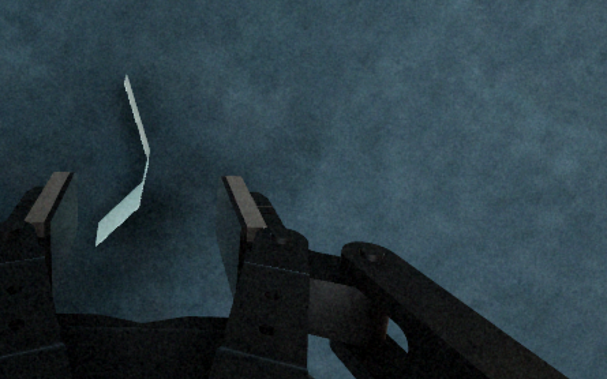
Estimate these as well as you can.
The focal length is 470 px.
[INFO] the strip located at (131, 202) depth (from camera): 0.186 m
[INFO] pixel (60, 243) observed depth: 0.119 m
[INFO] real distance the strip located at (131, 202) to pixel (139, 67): 0.056 m
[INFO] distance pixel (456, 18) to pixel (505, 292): 0.131 m
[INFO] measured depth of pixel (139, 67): 0.174 m
